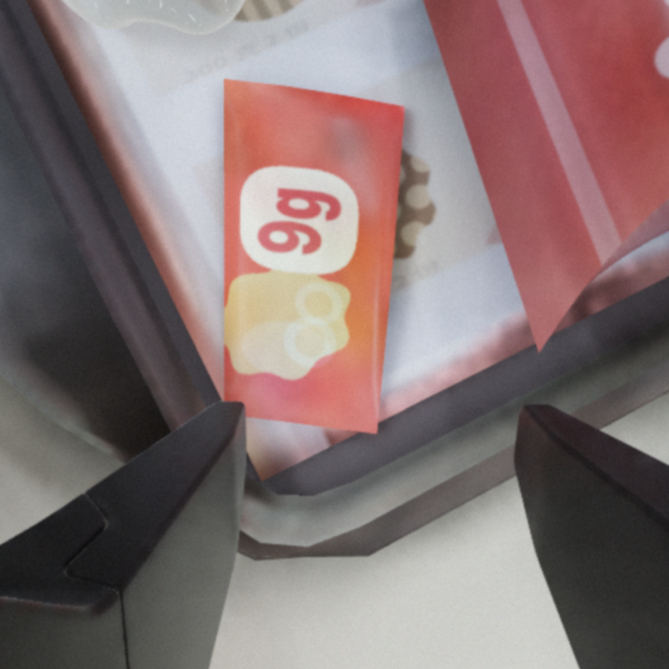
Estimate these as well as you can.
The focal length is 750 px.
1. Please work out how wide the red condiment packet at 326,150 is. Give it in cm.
4.1cm
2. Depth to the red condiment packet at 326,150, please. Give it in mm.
182mm
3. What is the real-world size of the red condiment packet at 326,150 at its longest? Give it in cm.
8.2cm
